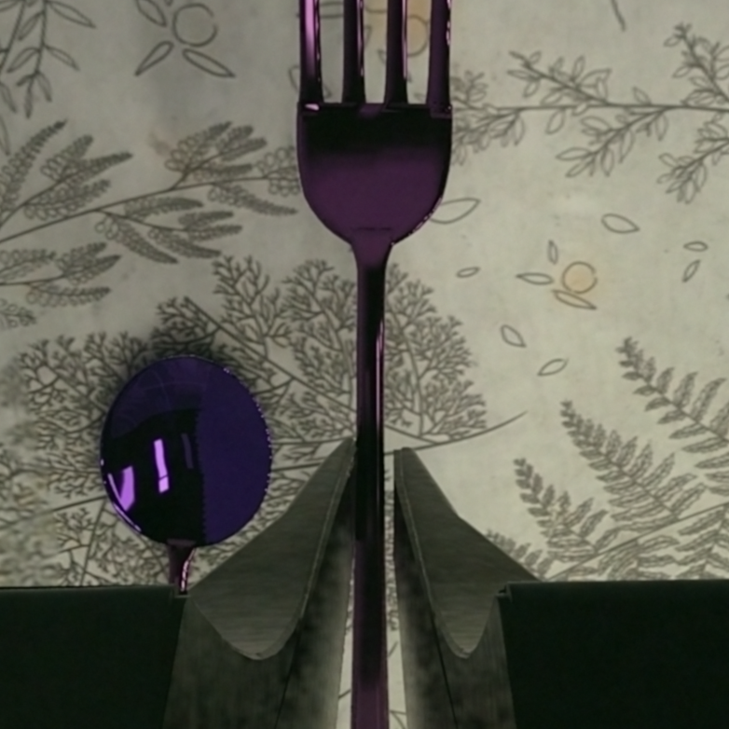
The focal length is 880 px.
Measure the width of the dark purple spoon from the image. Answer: 4.2 cm.
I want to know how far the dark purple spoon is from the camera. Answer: 20.4 cm.
